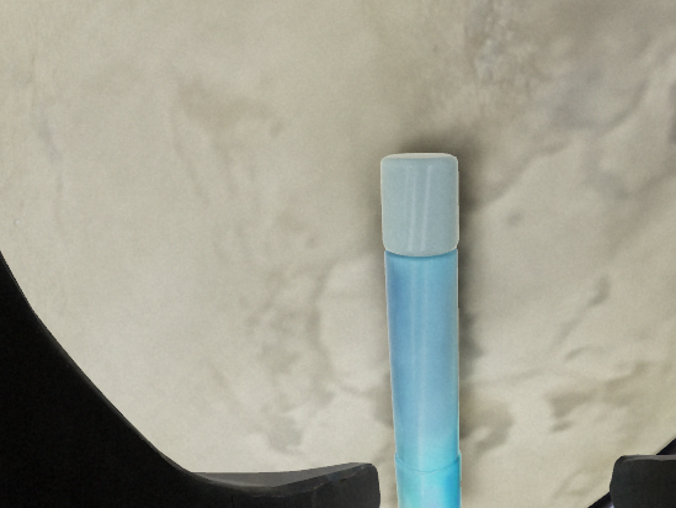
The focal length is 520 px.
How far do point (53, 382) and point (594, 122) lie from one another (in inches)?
5.76

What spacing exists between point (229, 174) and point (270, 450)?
0.096 m

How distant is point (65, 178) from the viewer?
163 millimetres

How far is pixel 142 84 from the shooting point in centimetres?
15.0

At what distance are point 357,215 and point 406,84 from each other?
40 mm

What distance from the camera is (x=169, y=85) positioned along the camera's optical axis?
14.9 centimetres

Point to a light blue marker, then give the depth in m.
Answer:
(431, 306), 0.133 m

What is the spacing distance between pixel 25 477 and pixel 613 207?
15.3 centimetres

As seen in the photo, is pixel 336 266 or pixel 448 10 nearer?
pixel 448 10

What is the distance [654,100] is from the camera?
12.7cm

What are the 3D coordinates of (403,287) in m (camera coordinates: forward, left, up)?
(0.134, -0.017, -0.009)

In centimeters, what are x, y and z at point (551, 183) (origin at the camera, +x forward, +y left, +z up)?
(13.9, -6.1, 2.0)

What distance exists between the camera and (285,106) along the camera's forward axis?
0.145m

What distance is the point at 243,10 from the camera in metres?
0.140

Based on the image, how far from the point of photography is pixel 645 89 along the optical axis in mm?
127

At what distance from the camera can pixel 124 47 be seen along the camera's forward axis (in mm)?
148

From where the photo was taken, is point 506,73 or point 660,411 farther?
point 660,411
